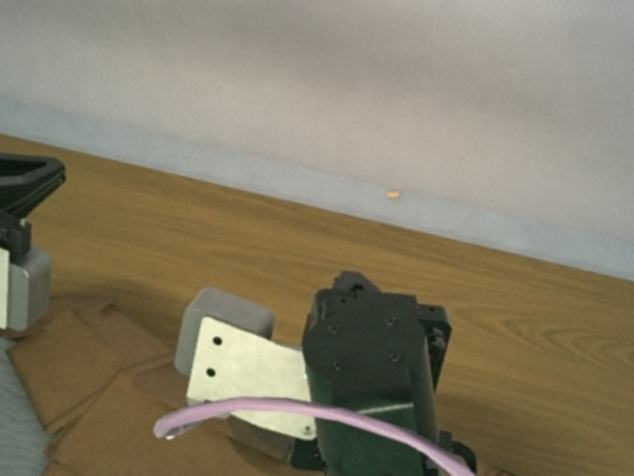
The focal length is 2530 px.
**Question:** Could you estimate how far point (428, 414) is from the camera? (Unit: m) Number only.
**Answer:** 1.16

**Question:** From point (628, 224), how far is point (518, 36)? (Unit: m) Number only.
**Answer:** 0.21

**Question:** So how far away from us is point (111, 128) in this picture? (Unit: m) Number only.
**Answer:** 1.99

